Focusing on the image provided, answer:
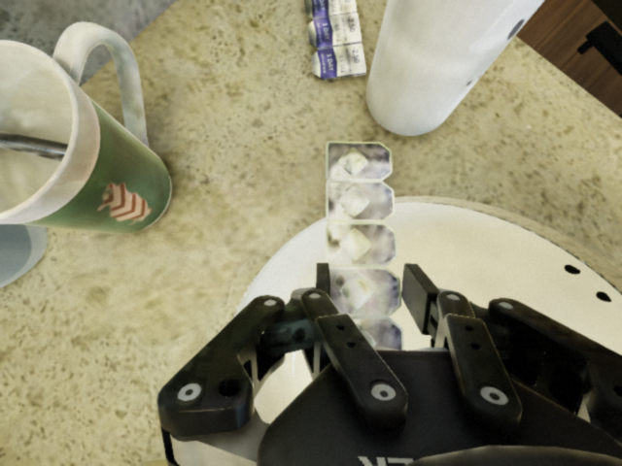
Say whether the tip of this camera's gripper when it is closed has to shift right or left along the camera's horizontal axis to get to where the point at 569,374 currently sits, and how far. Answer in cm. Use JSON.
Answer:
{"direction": "right", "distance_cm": 5.6}

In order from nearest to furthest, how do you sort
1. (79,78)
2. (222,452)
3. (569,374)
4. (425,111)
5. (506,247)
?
(222,452) → (569,374) → (79,78) → (425,111) → (506,247)

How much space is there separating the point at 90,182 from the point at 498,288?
382mm

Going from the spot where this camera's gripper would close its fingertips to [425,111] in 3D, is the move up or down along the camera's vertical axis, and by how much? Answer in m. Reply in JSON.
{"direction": "up", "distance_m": 0.109}

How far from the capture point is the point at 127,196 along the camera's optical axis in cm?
18.7

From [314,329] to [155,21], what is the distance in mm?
310

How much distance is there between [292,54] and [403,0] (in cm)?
13.6

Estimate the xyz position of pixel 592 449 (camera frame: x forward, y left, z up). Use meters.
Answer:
(0.063, -0.061, -0.047)

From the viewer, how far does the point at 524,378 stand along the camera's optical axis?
0.361ft

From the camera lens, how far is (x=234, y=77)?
25.5 centimetres

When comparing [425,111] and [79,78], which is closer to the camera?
[79,78]

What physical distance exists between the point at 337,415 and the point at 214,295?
0.182 meters

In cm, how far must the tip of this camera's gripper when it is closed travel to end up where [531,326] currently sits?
8.2

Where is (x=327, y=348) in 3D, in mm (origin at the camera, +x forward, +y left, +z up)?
(89, -5, -35)

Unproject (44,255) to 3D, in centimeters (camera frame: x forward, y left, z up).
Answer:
(24.2, 21.9, -1.9)

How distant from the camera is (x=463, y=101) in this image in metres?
0.244

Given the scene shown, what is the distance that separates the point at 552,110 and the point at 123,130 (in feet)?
1.056

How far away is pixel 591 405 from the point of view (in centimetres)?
7.9

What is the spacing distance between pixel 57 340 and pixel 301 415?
26.0 centimetres

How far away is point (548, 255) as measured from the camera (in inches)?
10.54

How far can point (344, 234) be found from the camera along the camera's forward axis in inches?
7.30

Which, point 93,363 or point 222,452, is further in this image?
point 93,363

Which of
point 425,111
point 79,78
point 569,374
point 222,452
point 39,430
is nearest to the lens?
point 222,452

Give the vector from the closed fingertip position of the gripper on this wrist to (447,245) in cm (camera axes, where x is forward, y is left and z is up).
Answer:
(15.2, -11.9, 1.3)

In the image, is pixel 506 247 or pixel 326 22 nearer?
pixel 326 22

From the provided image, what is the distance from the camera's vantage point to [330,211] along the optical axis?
0.189 meters

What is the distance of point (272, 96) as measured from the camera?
9.89 inches
